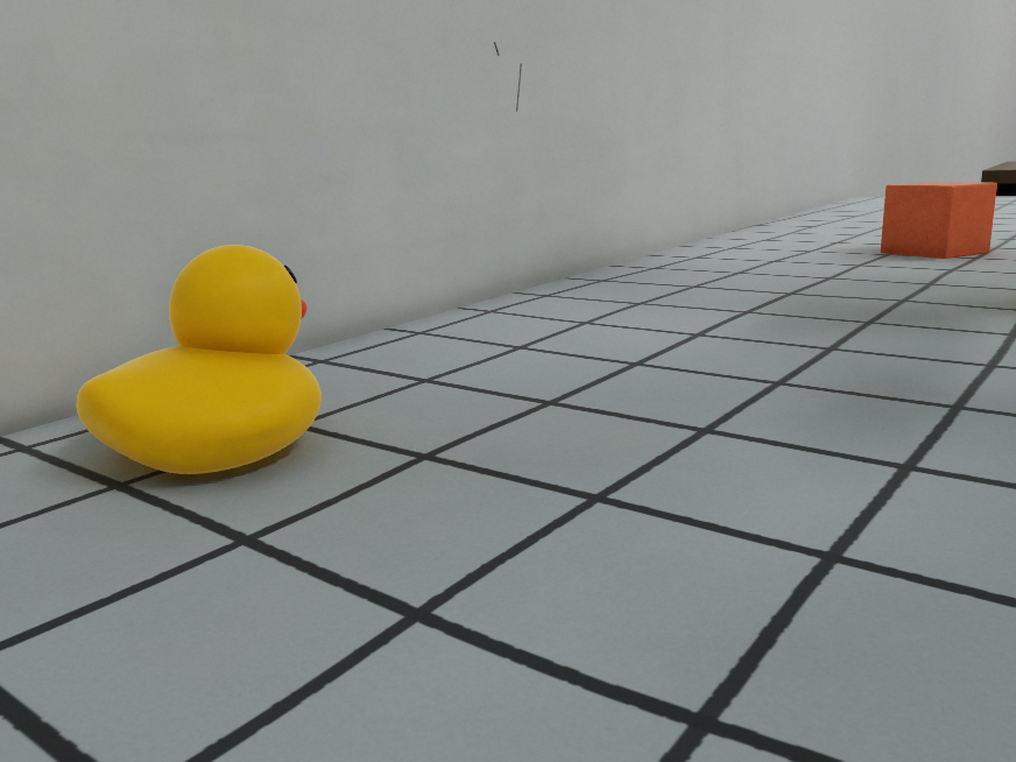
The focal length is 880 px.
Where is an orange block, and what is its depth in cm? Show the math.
Location: (946, 206)
Edge pixels: (939, 181), (939, 258)
Size in the image = 258 - 181 = 77 px
Real size: about 3.9 cm
Depth = focal length * real size / size in the image = 880 * 3.9 / 77 = 44.6 cm
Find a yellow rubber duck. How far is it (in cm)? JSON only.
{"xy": [141, 415], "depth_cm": 16.2}
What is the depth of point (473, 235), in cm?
35.8
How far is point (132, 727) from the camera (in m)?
0.10
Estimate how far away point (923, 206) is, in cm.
43.5
